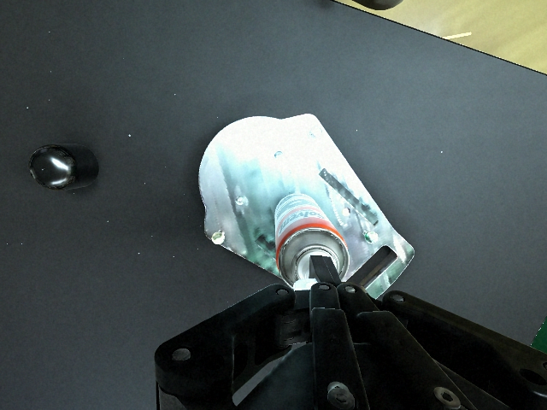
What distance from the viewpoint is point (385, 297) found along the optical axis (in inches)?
4.57

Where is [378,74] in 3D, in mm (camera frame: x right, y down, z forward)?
(121, -150, 323)

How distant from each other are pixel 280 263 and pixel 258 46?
251mm

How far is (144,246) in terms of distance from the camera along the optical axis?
36.6 cm

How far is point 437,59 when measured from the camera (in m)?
0.320

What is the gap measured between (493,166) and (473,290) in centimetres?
16.6

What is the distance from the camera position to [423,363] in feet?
0.252

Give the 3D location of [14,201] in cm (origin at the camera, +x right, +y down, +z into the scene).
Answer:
(-32.7, -0.5, 35.3)

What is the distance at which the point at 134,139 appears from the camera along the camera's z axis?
33.8cm

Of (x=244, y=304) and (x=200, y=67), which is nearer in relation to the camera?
(x=244, y=304)

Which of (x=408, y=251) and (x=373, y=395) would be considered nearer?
(x=373, y=395)

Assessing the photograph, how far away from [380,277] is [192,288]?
0.246 metres

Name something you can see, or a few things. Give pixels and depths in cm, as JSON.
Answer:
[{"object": "black cap", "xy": [64, 175], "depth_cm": 29.9}]

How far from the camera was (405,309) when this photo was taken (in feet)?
0.358

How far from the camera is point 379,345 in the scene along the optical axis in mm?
85

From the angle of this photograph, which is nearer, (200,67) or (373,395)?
(373,395)

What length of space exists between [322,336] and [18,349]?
0.516 metres

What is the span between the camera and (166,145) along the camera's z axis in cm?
33.9
